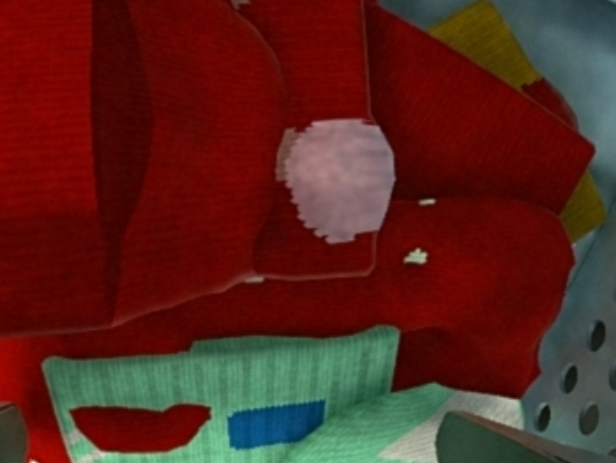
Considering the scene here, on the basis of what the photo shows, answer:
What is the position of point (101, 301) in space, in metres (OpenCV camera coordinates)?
(-0.024, 0.008, 0.066)

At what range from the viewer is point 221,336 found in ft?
0.395

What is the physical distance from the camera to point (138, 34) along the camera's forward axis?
0.213 feet

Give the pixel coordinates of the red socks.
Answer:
[120,36]

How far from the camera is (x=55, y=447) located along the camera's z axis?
0.404 ft

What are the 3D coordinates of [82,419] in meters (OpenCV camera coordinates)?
(-0.047, 0.039, 0.114)

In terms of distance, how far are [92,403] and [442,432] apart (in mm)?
77

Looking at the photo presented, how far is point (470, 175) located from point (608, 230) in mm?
50

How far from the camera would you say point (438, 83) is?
0.383 ft

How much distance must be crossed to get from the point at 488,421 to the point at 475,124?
0.199ft

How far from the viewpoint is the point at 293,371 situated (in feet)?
0.400

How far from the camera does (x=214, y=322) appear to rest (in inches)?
4.65

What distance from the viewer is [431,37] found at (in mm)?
113

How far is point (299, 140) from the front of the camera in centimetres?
9.3
